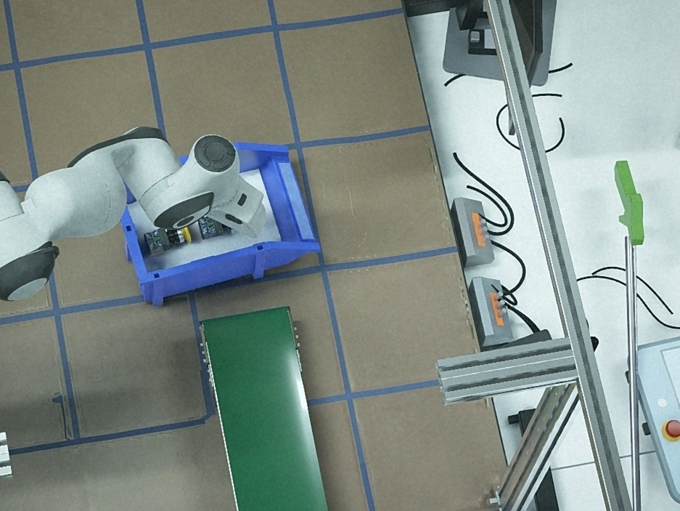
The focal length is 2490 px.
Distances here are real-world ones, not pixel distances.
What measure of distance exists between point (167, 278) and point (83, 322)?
203 mm

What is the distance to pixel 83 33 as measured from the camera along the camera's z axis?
15.055 ft

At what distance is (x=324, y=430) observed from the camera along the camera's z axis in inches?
171.60

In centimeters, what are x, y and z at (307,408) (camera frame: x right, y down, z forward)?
(-5.6, 26.3, 429.5)

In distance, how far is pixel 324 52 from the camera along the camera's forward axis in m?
4.606

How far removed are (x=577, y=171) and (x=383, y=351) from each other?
1.765ft

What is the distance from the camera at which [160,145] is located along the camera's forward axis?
162.61 inches

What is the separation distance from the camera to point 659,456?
441.7cm

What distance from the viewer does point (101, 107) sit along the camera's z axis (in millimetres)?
4541

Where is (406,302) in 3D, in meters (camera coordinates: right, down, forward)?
(0.118, 0.084, 4.449)

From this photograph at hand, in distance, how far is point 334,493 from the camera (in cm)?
432.2

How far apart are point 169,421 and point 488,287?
0.629 meters

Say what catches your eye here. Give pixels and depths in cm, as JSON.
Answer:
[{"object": "green conveyor belt", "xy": [267, 426], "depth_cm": 428.4}, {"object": "yellow-capped button", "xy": [153, 238], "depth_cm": 440.2}, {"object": "blue bin", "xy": [299, 219], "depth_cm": 442.4}, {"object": "grey box", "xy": [482, 299], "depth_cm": 447.8}]

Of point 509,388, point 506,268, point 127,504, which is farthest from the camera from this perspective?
point 506,268

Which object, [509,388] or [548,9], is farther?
[548,9]

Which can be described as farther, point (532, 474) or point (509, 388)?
point (532, 474)

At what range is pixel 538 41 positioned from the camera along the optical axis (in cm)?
417.8

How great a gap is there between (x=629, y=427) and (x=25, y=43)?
1.304m
